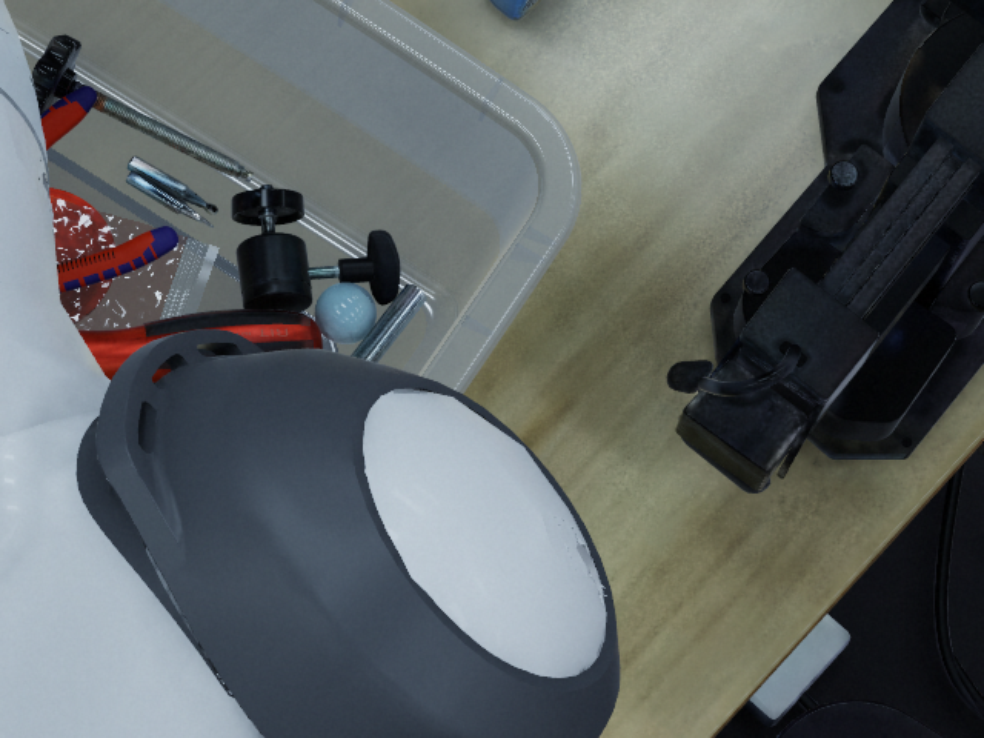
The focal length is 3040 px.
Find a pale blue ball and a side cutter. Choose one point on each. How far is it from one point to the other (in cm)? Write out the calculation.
Pale blue ball: at (342, 320), depth ≈ 120.6 cm
Side cutter: at (142, 248), depth ≈ 120.0 cm
Offset across the image ≈ 8.4 cm
Depth offset = 120.6 - 120.0 = 0.6 cm
Distance = √(offset across the image² + depth offset²) = √(8.4² + 0.6²) = 8.4 cm
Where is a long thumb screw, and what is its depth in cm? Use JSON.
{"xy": [209, 157], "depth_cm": 123.6}
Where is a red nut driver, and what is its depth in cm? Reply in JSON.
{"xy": [411, 292], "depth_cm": 121.6}
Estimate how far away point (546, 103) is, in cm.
127.4
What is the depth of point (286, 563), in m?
0.567
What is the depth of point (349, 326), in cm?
120.7
